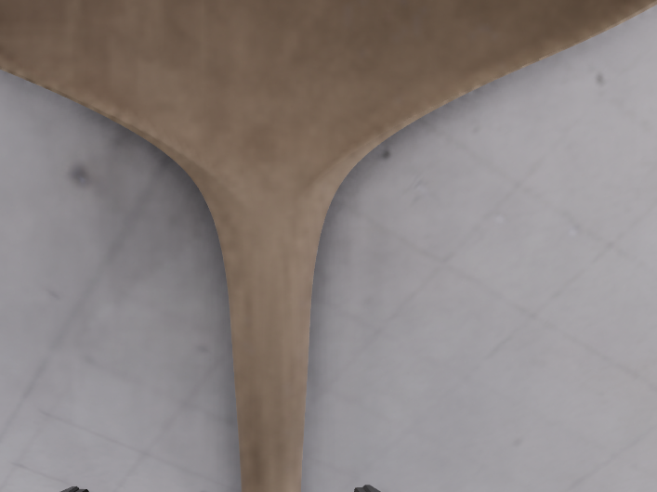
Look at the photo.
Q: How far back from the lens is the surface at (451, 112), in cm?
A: Close to 10.7 centimetres.
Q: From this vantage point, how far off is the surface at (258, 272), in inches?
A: The surface at (258, 272) sits about 4.1 inches away.
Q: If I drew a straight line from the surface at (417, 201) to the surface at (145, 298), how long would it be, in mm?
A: Around 55 millimetres.
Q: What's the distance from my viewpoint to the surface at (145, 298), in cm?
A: The depth is 12.1 centimetres.
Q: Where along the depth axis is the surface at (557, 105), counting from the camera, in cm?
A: Depth: 10.8 centimetres.
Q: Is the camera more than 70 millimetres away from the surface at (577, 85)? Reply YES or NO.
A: YES.
